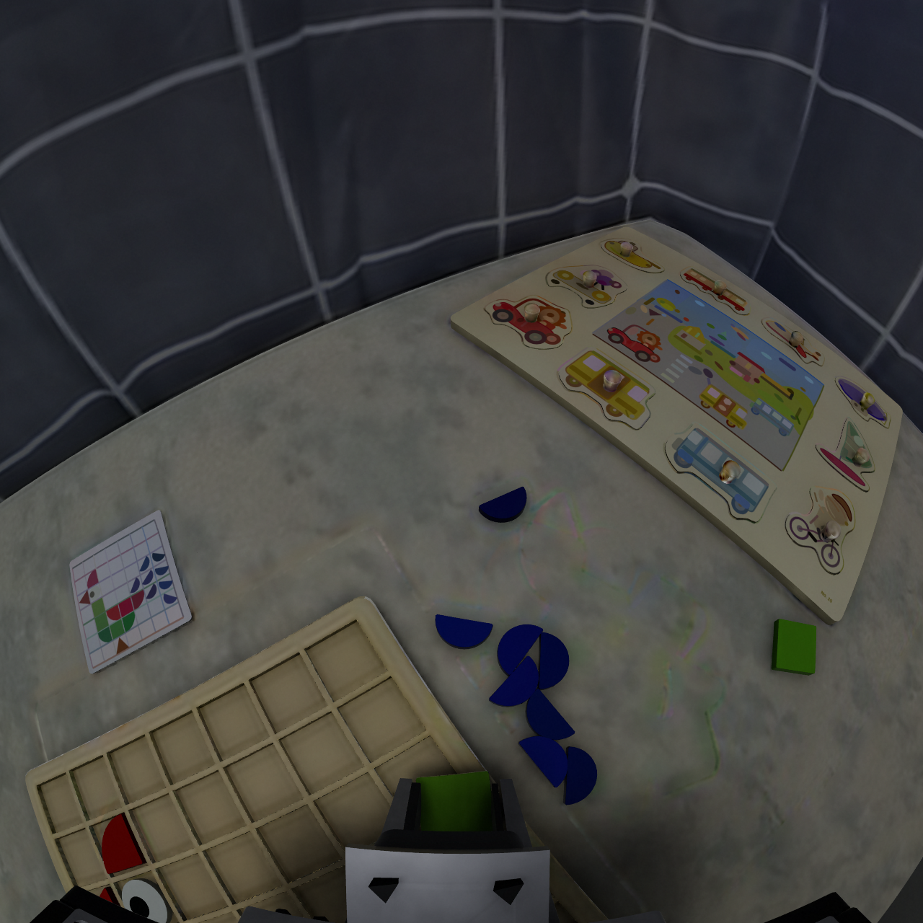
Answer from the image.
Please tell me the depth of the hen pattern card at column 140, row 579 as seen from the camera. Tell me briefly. About 20.3cm from the camera.
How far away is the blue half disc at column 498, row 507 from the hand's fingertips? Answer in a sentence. The blue half disc at column 498, row 507 is 13.0cm away.
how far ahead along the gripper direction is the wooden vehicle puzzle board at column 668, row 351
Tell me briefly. Looks like 13.8cm.
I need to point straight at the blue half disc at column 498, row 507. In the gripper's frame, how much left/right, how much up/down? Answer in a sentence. To center the blue half disc at column 498, row 507 on the tool axis, the gripper moves 1.9cm to the right and 9.8cm up.
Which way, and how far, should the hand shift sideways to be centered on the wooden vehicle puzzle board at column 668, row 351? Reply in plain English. 13.7cm to the right to line up with the wooden vehicle puzzle board at column 668, row 351.
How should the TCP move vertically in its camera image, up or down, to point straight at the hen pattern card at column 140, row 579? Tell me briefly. Up.
